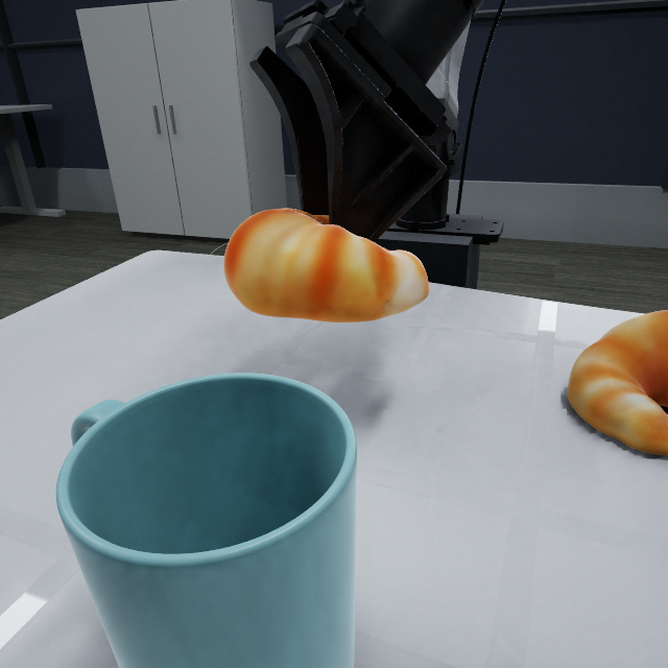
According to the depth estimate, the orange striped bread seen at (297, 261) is 10.1 inches from the camera.
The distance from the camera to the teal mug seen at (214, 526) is 7.9 inches.
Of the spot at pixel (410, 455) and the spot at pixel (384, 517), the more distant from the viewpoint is the spot at pixel (410, 455).
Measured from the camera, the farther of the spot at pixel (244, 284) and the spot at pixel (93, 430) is the spot at pixel (244, 284).
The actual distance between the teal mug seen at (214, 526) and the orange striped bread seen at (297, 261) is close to 4.8 inches.
